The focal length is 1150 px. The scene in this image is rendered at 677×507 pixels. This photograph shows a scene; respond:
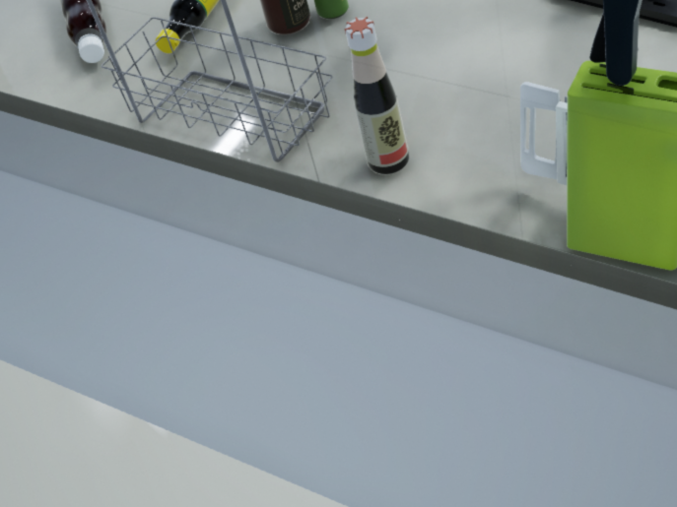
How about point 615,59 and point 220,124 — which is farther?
point 220,124

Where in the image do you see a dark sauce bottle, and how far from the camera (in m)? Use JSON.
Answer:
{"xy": [380, 106], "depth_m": 1.210}

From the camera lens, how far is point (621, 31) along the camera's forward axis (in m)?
0.935

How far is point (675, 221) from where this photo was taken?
1.053 meters

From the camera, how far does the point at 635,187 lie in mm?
1044

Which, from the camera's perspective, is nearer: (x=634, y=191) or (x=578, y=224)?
(x=634, y=191)

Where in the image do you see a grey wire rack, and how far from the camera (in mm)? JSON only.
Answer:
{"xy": [259, 108], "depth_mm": 1264}

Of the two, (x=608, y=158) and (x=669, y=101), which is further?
(x=608, y=158)

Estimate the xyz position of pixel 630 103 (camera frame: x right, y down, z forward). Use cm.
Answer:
(25.0, -12.9, 97.6)

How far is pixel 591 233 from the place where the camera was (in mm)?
1118

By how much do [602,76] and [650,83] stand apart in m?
0.043

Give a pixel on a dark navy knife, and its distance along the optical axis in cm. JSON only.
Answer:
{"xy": [622, 64], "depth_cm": 96.0}

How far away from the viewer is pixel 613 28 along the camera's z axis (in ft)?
3.075

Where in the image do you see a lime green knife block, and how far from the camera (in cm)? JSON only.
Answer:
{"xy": [609, 170], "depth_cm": 104.3}

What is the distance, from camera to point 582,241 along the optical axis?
113.3cm

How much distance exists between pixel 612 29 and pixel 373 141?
36.4cm

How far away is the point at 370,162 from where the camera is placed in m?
1.277

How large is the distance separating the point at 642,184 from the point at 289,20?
1.980 ft

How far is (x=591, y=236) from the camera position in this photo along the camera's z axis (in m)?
1.121

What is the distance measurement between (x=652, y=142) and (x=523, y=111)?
0.189 m

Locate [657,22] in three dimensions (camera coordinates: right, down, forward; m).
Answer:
(0.386, -0.280, 1.371)
